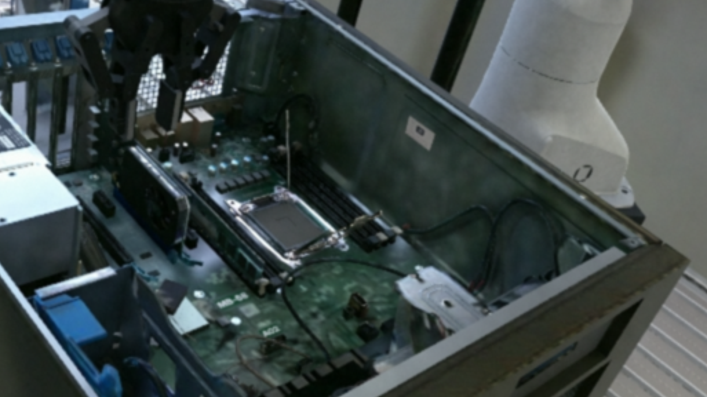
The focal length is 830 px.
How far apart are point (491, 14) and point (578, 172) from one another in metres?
0.848

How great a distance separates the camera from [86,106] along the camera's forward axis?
70.3cm

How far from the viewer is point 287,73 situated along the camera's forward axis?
0.842 metres

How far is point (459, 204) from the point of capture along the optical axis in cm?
73.0

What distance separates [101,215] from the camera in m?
0.698

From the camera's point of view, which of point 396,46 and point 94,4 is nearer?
point 94,4

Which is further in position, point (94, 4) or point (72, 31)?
point (94, 4)

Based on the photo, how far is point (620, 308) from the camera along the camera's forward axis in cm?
53.3

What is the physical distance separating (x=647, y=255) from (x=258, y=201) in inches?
13.62

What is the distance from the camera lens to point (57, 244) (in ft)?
1.590

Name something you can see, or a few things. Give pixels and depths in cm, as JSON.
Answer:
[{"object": "circuit card", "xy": [117, 156], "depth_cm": 69.8}]

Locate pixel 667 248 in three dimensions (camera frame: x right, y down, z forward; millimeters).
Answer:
(223, 36, 599)

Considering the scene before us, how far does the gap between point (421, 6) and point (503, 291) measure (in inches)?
46.88

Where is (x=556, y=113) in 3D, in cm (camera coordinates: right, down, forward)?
(20.6, -8.6, 85.5)

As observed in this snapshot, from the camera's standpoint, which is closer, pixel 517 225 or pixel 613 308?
pixel 613 308

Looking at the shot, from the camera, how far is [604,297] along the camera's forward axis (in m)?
0.532

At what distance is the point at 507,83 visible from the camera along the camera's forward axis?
0.858 metres

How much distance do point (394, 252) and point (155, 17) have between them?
0.314m
